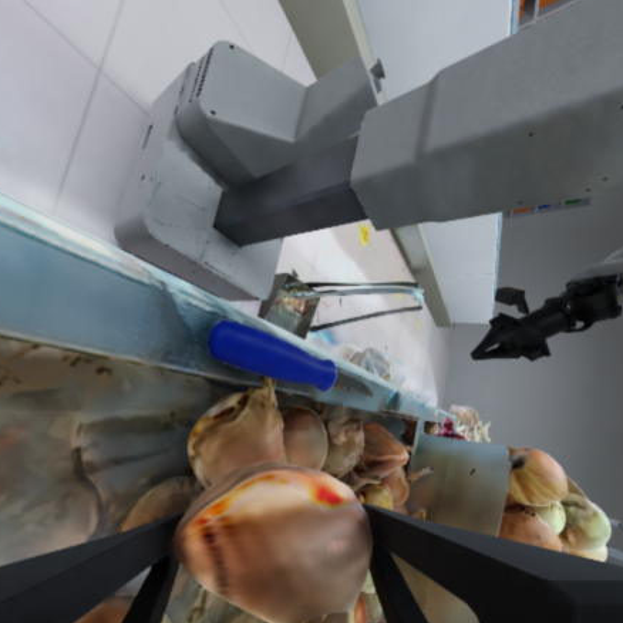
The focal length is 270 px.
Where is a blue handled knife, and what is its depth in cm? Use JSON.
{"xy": [243, 354], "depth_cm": 15.4}
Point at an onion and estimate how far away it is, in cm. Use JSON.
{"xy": [296, 541], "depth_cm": 7.6}
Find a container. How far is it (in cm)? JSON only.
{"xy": [280, 315], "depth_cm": 145.8}
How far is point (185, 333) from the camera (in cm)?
14.3
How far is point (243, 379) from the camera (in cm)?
18.1
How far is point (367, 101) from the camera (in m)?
0.61
